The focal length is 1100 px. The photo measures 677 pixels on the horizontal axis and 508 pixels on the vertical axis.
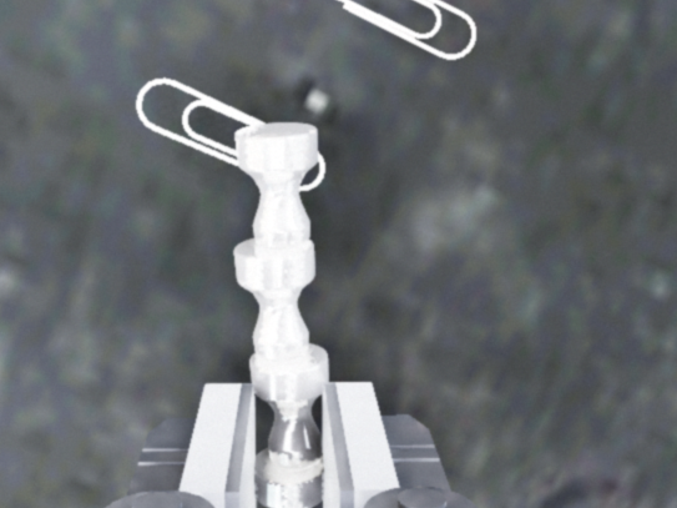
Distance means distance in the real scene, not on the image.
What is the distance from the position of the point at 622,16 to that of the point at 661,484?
3.09 inches

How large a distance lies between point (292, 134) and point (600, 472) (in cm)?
8.5

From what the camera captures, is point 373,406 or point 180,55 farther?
point 180,55

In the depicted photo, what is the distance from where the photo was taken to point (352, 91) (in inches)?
6.64

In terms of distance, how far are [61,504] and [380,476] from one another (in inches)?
3.15

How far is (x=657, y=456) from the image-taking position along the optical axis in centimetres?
18.6

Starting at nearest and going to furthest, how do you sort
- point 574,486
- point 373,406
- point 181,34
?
1. point 373,406
2. point 181,34
3. point 574,486

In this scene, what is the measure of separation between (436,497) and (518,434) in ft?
0.241

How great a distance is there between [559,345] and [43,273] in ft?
0.275

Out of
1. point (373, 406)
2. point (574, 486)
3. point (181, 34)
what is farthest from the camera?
point (574, 486)

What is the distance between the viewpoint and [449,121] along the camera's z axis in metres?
0.171

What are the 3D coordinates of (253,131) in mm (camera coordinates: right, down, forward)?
(-11, -16, 146)

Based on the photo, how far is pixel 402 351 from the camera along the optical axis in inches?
7.06

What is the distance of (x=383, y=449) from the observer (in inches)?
5.15

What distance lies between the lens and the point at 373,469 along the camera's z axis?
0.412ft

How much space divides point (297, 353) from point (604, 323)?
0.057 meters

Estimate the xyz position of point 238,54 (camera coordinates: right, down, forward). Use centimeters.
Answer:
(-1.5, -3.0, 16.7)

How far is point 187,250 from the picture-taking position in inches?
6.83

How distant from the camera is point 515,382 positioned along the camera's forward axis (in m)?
0.182

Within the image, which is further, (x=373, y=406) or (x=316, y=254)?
(x=316, y=254)

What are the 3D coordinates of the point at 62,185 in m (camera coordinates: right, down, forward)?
(-0.043, -0.011, 0.170)

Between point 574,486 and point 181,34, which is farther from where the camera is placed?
point 574,486

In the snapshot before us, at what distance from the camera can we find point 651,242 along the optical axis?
0.177m
